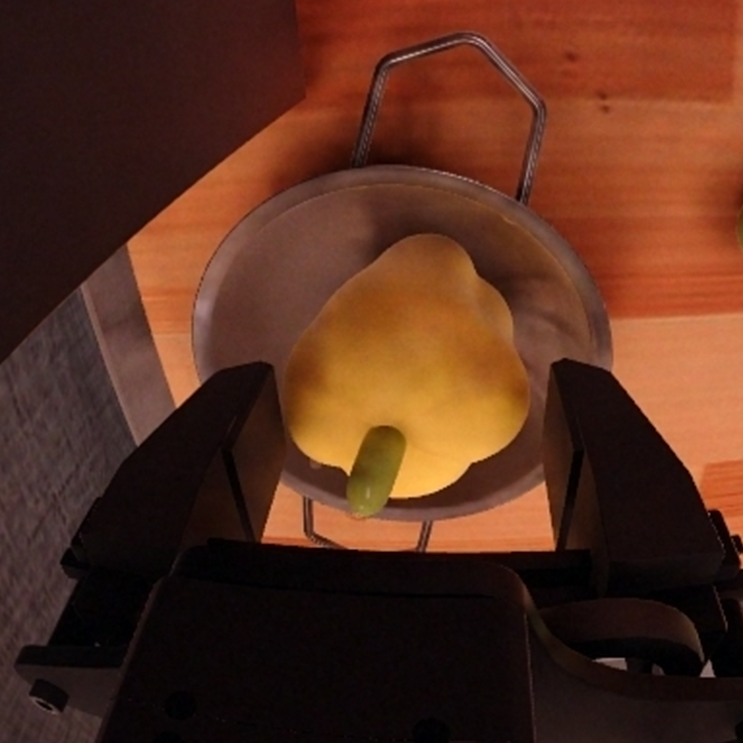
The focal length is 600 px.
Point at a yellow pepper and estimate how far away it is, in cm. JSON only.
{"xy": [386, 370], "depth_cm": 10.4}
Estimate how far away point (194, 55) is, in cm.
7.5
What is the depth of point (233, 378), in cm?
10.3
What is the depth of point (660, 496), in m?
0.075
